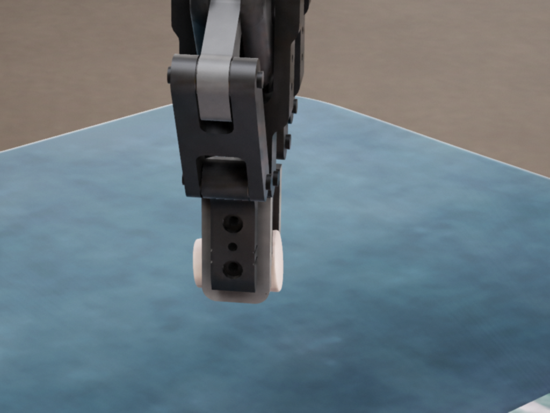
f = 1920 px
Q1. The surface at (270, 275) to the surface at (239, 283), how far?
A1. 1.2 cm

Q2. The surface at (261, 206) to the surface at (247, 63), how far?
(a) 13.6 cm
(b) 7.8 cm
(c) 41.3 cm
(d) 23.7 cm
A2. (b)

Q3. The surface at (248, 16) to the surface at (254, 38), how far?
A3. 1.0 cm

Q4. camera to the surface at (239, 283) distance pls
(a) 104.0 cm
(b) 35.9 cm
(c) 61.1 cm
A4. (c)

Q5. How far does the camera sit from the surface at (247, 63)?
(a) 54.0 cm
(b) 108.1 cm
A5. (a)

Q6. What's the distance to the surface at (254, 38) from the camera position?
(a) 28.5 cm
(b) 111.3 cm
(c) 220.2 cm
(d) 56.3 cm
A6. (d)

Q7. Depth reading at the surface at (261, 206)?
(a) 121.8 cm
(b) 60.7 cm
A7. (b)

